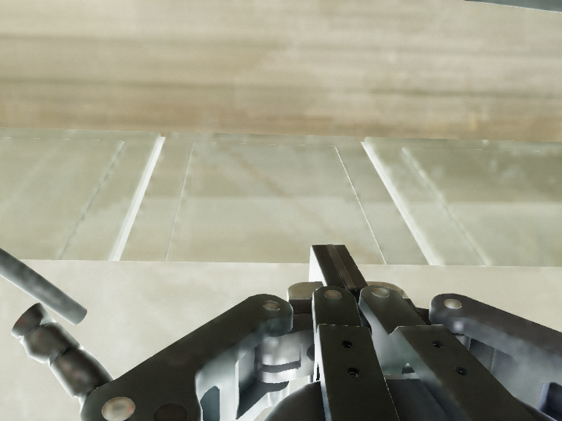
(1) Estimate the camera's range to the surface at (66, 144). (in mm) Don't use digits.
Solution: seven hundred twenty-five millimetres
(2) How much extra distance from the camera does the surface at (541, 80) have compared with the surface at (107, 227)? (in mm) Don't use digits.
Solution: three hundred ninety-nine millimetres
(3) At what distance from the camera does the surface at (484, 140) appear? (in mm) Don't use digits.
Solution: eight hundred sixty-five millimetres
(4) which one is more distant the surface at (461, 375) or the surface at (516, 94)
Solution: the surface at (516, 94)
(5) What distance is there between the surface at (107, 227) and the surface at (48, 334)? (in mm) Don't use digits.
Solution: four hundred sixty-six millimetres
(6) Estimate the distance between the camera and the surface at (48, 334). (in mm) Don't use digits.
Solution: one hundred two millimetres
